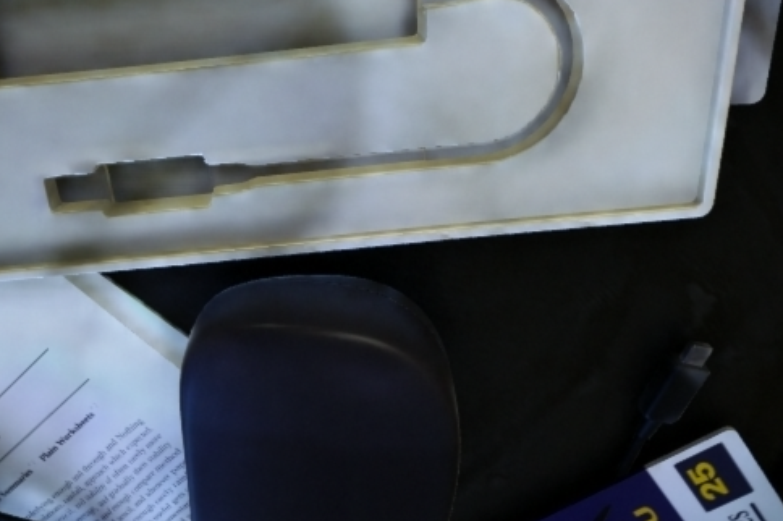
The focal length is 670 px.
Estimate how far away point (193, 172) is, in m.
0.18
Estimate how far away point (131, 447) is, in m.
0.22
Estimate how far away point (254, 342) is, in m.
0.16
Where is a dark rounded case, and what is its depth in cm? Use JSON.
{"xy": [321, 411], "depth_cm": 17.0}
